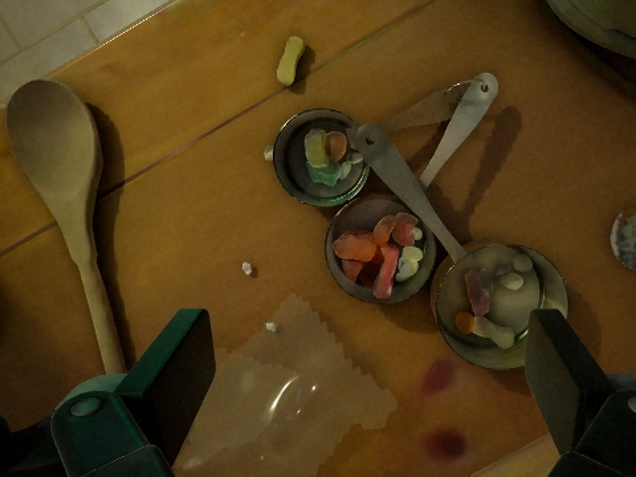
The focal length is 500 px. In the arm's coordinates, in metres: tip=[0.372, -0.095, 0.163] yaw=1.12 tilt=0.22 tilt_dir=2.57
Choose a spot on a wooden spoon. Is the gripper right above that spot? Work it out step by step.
Wooden spoon: pixel (68, 175)
Going straight down, the gripper lands at: (366, 237)
Error right in the picture ≈ -0.194 m
Error up in the picture ≈ 0.041 m
Picture right, in the arm's axes = (cos(yaw), sin(yaw)) = (cos(1.12), sin(1.12)) = (0.436, 0.900)
Picture up, in the arm's axes = (-sin(yaw), cos(yaw)) = (-0.900, 0.436)
Move = error right × picture right + error up × picture up = -0.194 × (0.436, 0.900) + 0.041 × (-0.900, 0.436) = (-0.121, -0.157) m
Target = tip + move = (0.372, -0.095) + (-0.121, -0.157) = (0.251, -0.252) m
Length of the move = √((-0.121)² + (-0.157)²) = 0.198 m
Lined up (within 0.02 m)? 0.198 ≥ 0.02, so no
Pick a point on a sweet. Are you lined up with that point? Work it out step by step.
Sweet: pixel (316, 151)
Going straight down, the gripper lands at: (366, 237)
Error right in the picture ≈ -0.032 m
Error up in the picture ≈ 0.055 m
Picture right, in the arm's axes = (cos(yaw), sin(yaw)) = (cos(1.12), sin(1.12)) = (0.436, 0.900)
Picture up, in the arm's axes = (-sin(yaw), cos(yaw)) = (-0.900, 0.436)
Move = error right × picture right + error up × picture up = -0.032 × (0.436, 0.900) + 0.055 × (-0.900, 0.436) = (-0.063, -0.005) m
Target = tip + move = (0.372, -0.095) + (-0.063, -0.005) = (0.309, -0.100) m
Length of the move = √((-0.063)² + (-0.005)²) = 0.063 m
Lined up (within 0.02 m)? 0.063 ≥ 0.02, so no
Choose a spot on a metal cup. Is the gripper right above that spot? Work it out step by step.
Metal cup: pixel (445, 286)
Going straight down, the gripper lands at: (366, 237)
Error right in the picture ≈ 0.056 m
Error up in the picture ≈ -0.038 m
Picture right, in the arm's axes = (cos(yaw), sin(yaw)) = (cos(1.12), sin(1.12)) = (0.436, 0.900)
Picture up, in the arm's axes = (-sin(yaw), cos(yaw)) = (-0.900, 0.436)
Move = error right × picture right + error up × picture up = 0.056 × (0.436, 0.900) + (-0.038) × (-0.900, 0.436) = (0.059, 0.034) m
Target = tip + move = (0.372, -0.095) + (0.059, 0.034) = (0.431, -0.061) m
Length of the move = √(0.059² + 0.034²) = 0.068 m
Lined up (within 0.02 m)? 0.068 ≥ 0.02, so no
